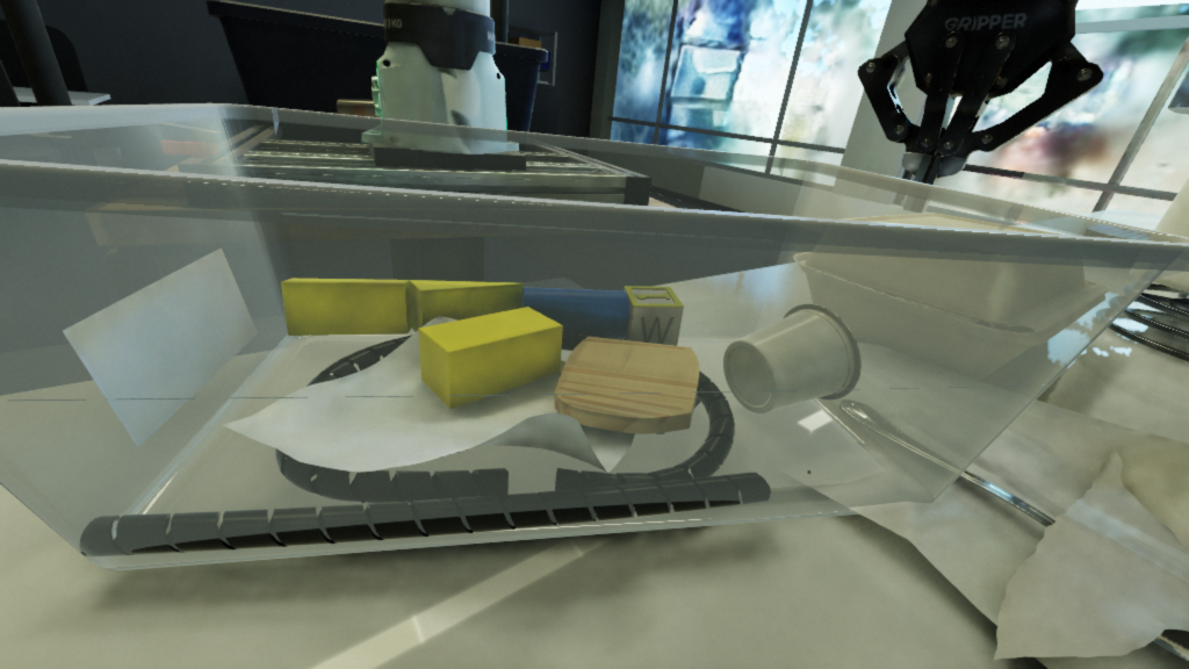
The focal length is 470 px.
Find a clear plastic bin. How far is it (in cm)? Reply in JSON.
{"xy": [181, 304], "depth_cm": 9.0}
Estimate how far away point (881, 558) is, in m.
0.166
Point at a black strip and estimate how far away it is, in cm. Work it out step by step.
Pixel: (408, 527)
Edges: (177, 547), (590, 514)
Size in the image = √((590 - 177)² + (547 - 514)²) = 414 px
True size ≈ 11.5 cm
Distance from the camera = focal length × true size / size in the image = 470 × 11.5 / 414 = 13.1 cm
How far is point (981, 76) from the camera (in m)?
0.281
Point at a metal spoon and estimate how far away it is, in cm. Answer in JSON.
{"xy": [980, 483], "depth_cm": 19.2}
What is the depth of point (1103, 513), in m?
0.186
